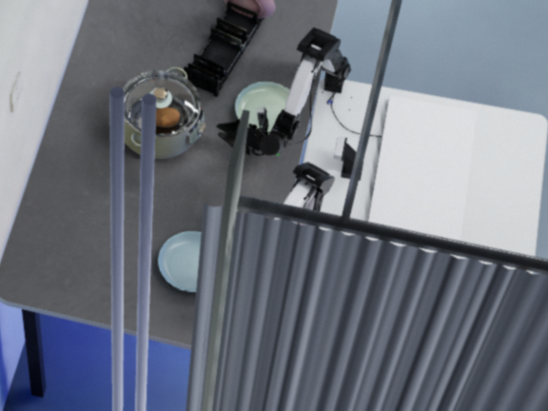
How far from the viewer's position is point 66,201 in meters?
4.57

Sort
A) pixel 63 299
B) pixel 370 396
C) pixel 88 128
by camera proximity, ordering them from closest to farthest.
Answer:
pixel 370 396 < pixel 63 299 < pixel 88 128

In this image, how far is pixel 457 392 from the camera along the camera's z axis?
2798mm

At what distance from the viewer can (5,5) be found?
3850mm

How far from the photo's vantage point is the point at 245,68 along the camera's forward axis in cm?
487.8

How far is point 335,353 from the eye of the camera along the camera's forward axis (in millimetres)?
2768

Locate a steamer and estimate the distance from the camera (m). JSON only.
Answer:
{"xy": [163, 144], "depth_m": 4.582}

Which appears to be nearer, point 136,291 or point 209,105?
point 136,291

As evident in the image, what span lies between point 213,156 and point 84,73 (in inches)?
19.42

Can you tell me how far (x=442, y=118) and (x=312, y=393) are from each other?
2.01m

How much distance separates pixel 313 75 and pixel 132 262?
743 mm

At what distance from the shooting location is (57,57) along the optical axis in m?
4.66

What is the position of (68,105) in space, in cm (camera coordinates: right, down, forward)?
(-62.2, -30.5, 474.9)

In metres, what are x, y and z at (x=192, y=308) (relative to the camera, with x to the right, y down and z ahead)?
(-0.229, 0.291, 4.420)

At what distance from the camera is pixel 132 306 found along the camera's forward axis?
440.7 centimetres

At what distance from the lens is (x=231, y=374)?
2.93 m

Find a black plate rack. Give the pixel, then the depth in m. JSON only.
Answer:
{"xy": [235, 37], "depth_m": 4.841}

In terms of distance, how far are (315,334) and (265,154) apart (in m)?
1.80

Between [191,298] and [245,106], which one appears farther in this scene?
[245,106]
